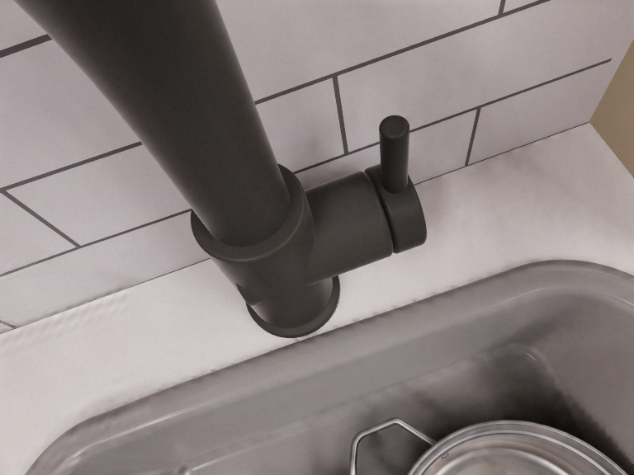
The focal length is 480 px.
Please verify whether the lens is less than 30 cm from the point at (39,292). (yes/no)
=> yes
The point at (605,148): more than 38 cm from the lens or not? (yes/no)
=> no
Along the viewing direction, how far away is the point at (375,120)? (Unit: centimeters)
=> 15.7
